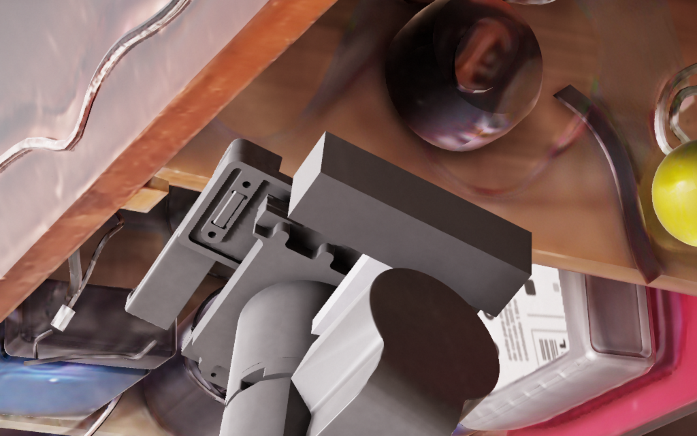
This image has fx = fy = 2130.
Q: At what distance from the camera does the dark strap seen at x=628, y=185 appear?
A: 121.5cm
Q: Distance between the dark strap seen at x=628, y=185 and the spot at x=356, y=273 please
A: 44.6cm
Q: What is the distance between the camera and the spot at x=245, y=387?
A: 81.1cm
